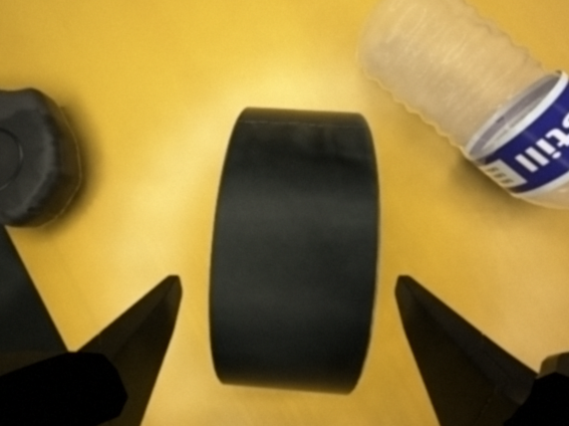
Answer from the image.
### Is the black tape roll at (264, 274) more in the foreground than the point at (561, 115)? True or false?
True

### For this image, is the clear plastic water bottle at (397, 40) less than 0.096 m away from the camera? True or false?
False

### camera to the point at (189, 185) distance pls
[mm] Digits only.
217

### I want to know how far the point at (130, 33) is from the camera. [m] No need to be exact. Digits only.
0.22

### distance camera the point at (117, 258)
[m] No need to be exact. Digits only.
0.22

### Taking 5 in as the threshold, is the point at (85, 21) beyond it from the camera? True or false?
True

